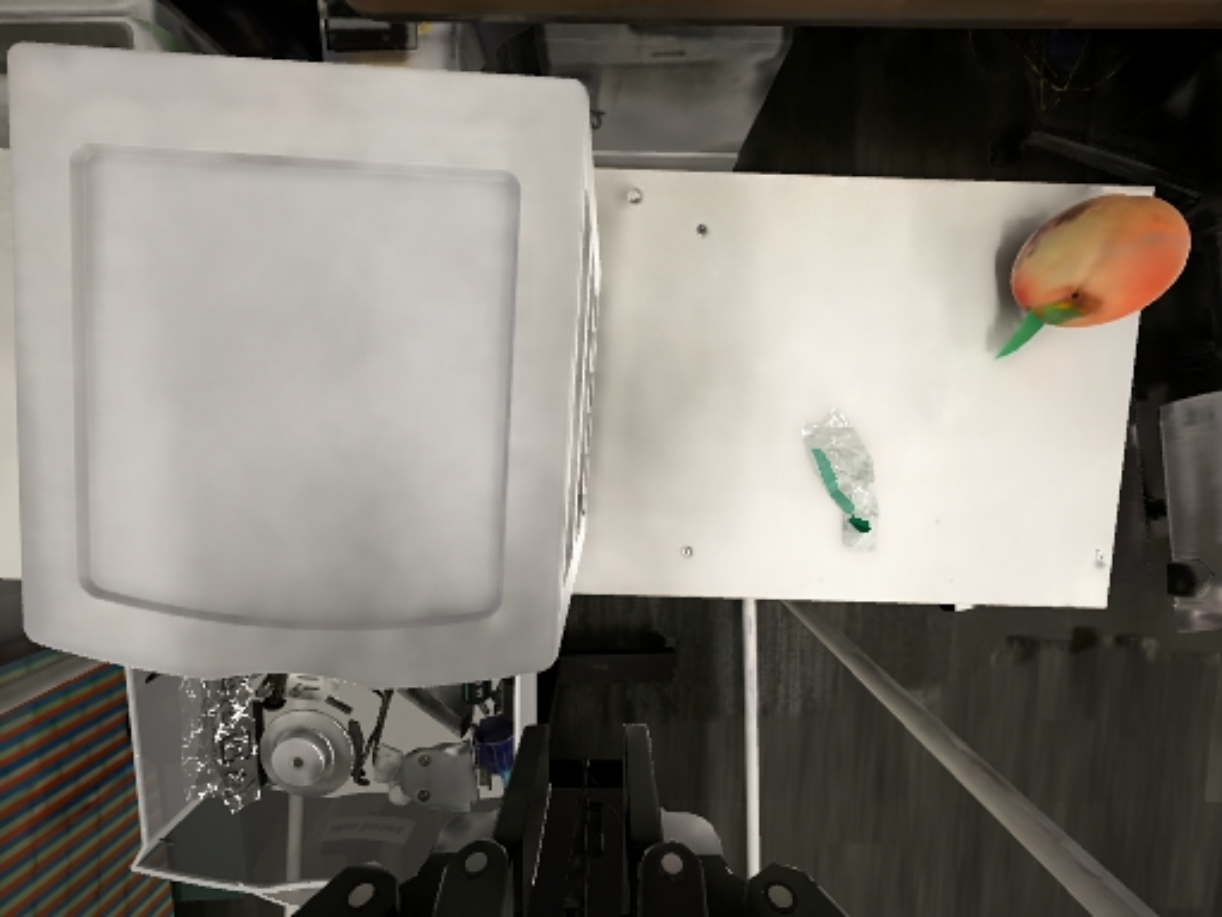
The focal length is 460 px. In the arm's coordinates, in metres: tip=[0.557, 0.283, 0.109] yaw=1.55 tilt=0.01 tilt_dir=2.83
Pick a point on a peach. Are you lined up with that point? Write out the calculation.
Peach: pixel (1137, 261)
Going straight down, the gripper lands at: (600, 554)
Error right in the picture ≈ 0.293 m
Error up in the picture ≈ 0.181 m
Picture right, in the arm's axes = (cos(yaw), sin(yaw)) = (cos(1.55), sin(1.55)) = (0.021, 1.000)
Picture up, in the arm's axes = (-sin(yaw), cos(yaw)) = (-1.000, 0.021)
Move = error right × picture right + error up × picture up = 0.293 × (0.021, 1.000) + 0.181 × (-1.000, 0.021) = (-0.175, 0.297) m
Target = tip + move = (0.557, 0.283) + (-0.175, 0.297) = (0.382, 0.580) m
Length of the move = √((-0.175)² + 0.297²) = 0.345 m
Lined up (within 0.02 m)? 0.345 ≥ 0.02, so no
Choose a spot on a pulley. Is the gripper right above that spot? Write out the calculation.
Pulley: pixel (306, 746)
Going straight down, the gripper lands at: (600, 554)
Error right in the picture ≈ -0.129 m
Error up in the picture ≈ -0.049 m
Picture right, in the arm's axes = (cos(yaw), sin(yaw)) = (cos(1.55), sin(1.55)) = (0.021, 1.000)
Picture up, in the arm's axes = (-sin(yaw), cos(yaw)) = (-1.000, 0.021)
Move = error right × picture right + error up × picture up = -0.129 × (0.021, 1.000) + (-0.049) × (-1.000, 0.021) = (0.046, -0.130) m
Target = tip + move = (0.557, 0.283) + (0.046, -0.130) = (0.603, 0.153) m
Length of the move = √(0.046² + (-0.130)²) = 0.138 m
Lined up (within 0.02 m)? 0.138 ≥ 0.02, so no
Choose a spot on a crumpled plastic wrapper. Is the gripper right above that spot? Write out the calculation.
Crumpled plastic wrapper: pixel (836, 450)
Going straight down, the gripper lands at: (600, 554)
Error right in the picture ≈ 0.161 m
Error up in the picture ≈ 0.076 m
Picture right, in the arm's axes = (cos(yaw), sin(yaw)) = (cos(1.55), sin(1.55)) = (0.021, 1.000)
Picture up, in the arm's axes = (-sin(yaw), cos(yaw)) = (-1.000, 0.021)
Move = error right × picture right + error up × picture up = 0.161 × (0.021, 1.000) + 0.076 × (-1.000, 0.021) = (-0.073, 0.163) m
Target = tip + move = (0.557, 0.283) + (-0.073, 0.163) = (0.484, 0.446) m
Length of the move = √((-0.073)² + 0.163²) = 0.179 m
Lined up (within 0.02 m)? 0.179 ≥ 0.02, so no
